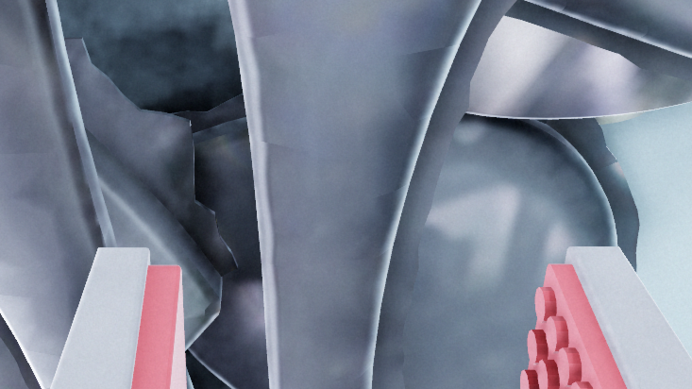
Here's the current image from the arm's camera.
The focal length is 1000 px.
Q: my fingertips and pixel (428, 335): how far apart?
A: The fingertips are 93mm from pixel (428, 335).
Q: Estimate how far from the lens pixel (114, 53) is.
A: It's roughly 186mm from the lens.
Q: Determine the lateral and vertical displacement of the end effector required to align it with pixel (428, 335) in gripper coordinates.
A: You'd move 23mm to the right and 60mm down.
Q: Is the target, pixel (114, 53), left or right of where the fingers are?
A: Left, judging by the image.
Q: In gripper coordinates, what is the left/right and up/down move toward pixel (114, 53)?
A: Go 35mm to the left and 16mm down.
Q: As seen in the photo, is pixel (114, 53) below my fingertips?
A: No.
